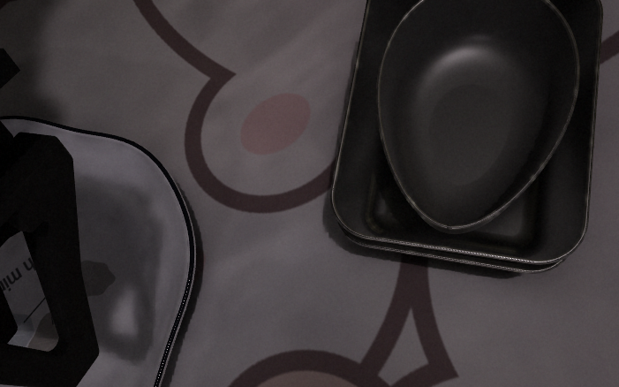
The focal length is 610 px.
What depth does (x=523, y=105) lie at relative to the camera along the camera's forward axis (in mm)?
295

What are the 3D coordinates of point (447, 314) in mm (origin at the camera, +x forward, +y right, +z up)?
(299, 67, -59)

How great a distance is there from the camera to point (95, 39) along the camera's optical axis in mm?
387

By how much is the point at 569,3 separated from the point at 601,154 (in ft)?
0.257

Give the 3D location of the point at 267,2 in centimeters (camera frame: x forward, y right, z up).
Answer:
(37.1, -2.5, 11.7)

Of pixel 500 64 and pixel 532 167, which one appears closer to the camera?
pixel 532 167

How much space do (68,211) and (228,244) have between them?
170mm

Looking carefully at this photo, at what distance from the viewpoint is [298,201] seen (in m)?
0.330

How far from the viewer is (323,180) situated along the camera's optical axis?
331 millimetres

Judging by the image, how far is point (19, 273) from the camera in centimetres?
34.3

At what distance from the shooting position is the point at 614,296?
0.288 m

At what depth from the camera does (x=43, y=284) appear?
17.6 centimetres

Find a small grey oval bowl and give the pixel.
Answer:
(463,153)

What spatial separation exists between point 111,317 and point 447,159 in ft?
0.634

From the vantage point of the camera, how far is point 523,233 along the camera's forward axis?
11.09 inches

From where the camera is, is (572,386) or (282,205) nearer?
(572,386)

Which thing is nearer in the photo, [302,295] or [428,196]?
[428,196]

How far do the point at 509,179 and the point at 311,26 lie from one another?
151 millimetres
